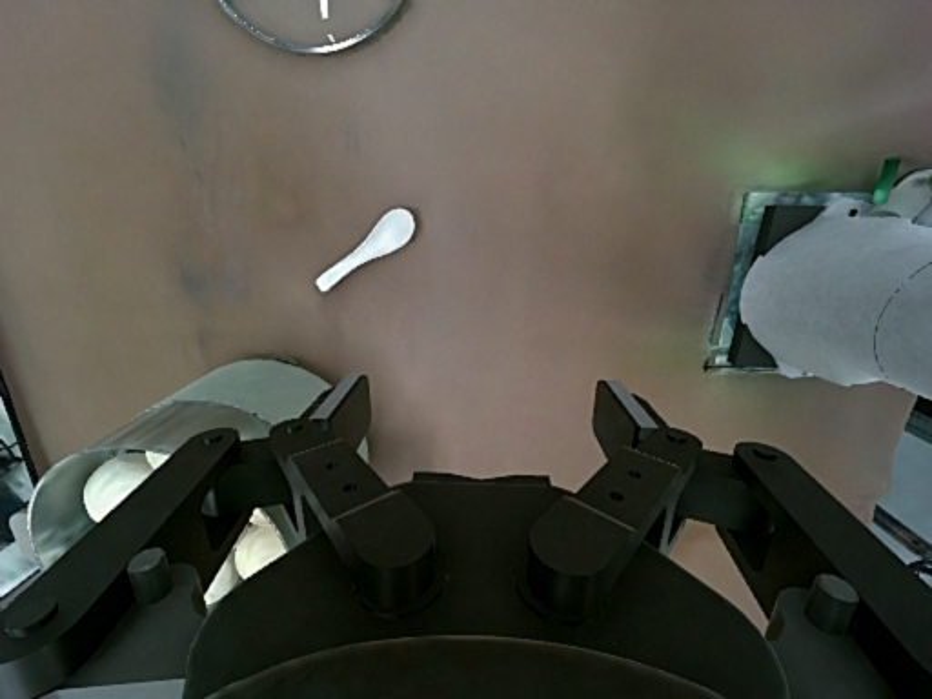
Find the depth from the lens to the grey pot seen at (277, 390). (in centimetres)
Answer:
42.2
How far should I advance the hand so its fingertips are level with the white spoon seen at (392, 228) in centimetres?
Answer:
31.8
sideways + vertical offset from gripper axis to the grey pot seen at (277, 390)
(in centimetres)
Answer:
left: 21.7, down: 10.9
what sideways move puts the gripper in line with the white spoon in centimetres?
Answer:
left: 10.2
